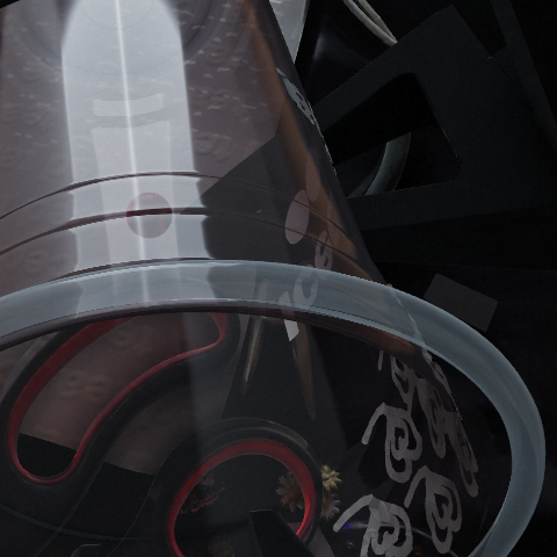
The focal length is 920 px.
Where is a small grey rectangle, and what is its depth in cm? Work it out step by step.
Pixel: (457, 306)
Edge pixels: (429, 285), (491, 316)
Span in the image = √((491 − 429)² + (316 − 285)²) = 69 px
Actual span ≈ 2.0 cm
Depth = focal length × actual span ÷ span in the image = 920 × 2.0 ÷ 69 = 26.7 cm
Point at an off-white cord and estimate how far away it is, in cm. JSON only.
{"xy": [370, 14], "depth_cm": 32.7}
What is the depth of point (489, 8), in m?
0.338
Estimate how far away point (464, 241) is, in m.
0.169
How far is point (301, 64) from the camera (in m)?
0.329
